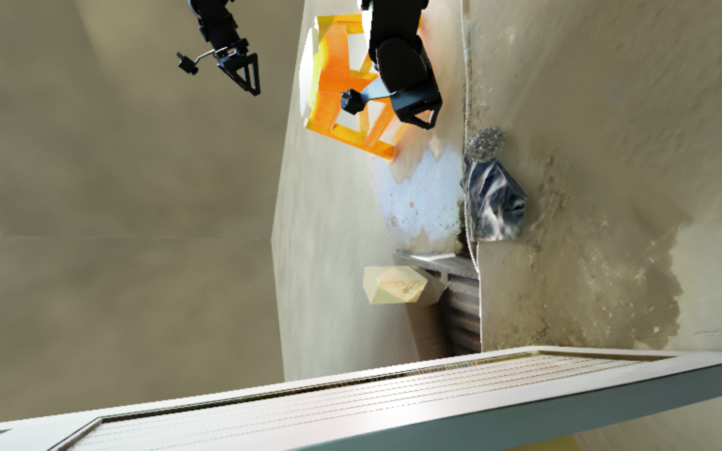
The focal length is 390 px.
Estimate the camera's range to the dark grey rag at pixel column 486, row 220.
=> About 73.7 cm.
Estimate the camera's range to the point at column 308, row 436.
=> About 22.2 cm.
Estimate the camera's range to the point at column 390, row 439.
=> About 22.0 cm.
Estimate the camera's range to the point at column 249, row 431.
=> About 28.3 cm.
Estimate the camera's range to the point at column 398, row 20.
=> About 45.3 cm.
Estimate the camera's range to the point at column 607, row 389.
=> About 28.2 cm.
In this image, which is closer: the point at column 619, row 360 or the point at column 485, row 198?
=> The point at column 619, row 360.
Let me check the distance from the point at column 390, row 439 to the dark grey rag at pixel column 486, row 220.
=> About 57.6 cm.
